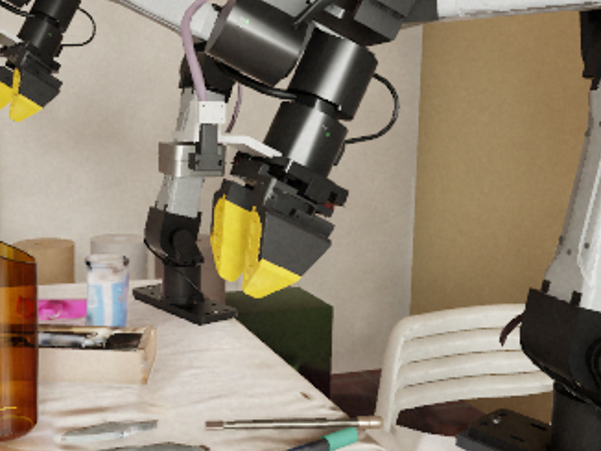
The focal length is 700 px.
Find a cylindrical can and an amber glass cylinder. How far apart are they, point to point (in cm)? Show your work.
Cylindrical can: pixel (107, 291), depth ≈ 93.5 cm
Amber glass cylinder: pixel (10, 291), depth ≈ 64.5 cm
Offset in the image plane ≈ 6.9 cm
Depth offset = 93.5 − 64.5 = 29.0 cm
Straight-line distance = √(offset in the image plane² + depth offset²) = √(6.9² + 29.0²) = 29.8 cm
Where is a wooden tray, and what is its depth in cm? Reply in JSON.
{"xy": [54, 363], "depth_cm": 80.4}
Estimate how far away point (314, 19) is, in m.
0.542
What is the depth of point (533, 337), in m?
0.616
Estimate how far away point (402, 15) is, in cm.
50.5
